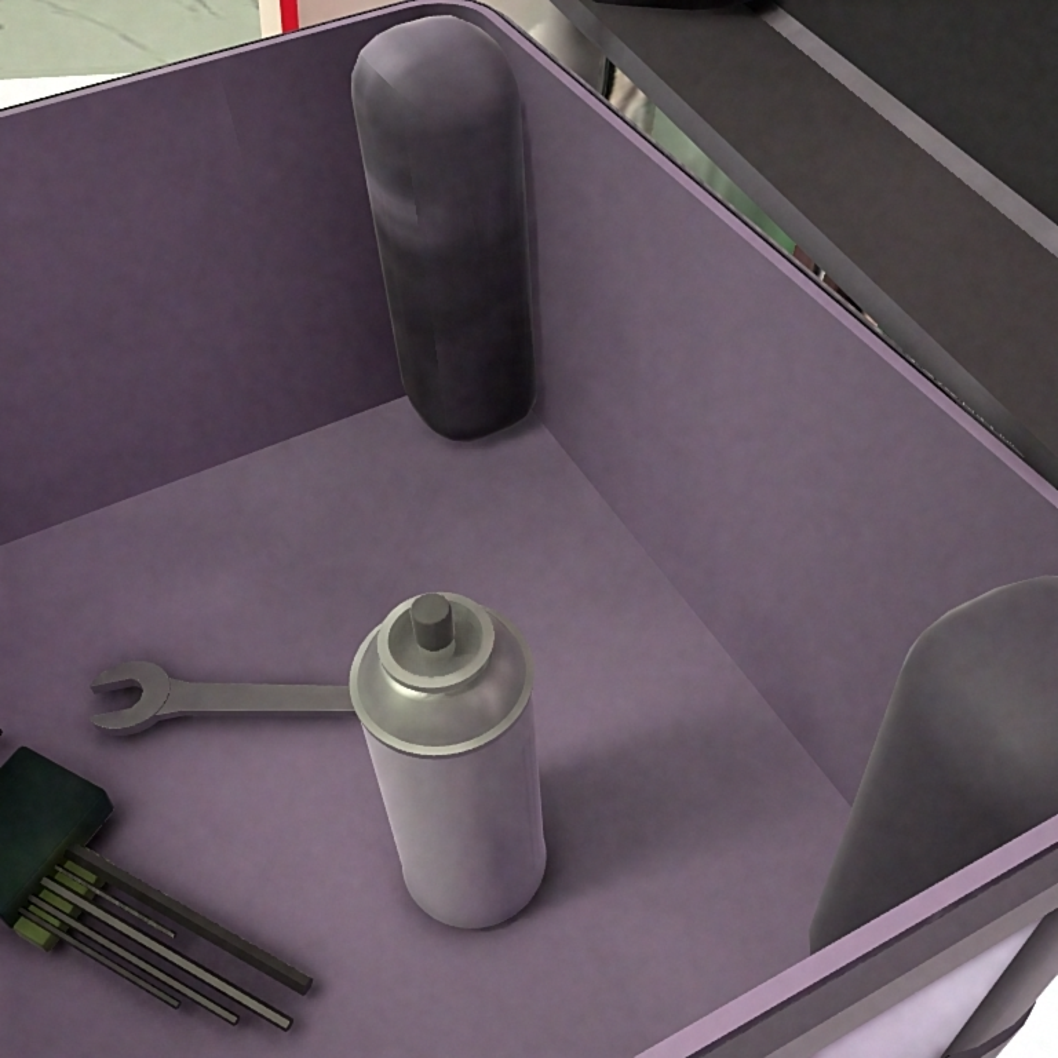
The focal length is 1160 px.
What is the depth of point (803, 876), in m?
0.412
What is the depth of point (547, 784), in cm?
44.1
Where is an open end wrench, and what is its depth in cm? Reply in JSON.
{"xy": [255, 697], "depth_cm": 46.3}
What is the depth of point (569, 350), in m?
0.501
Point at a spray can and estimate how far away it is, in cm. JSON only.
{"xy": [448, 754], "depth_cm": 31.2}
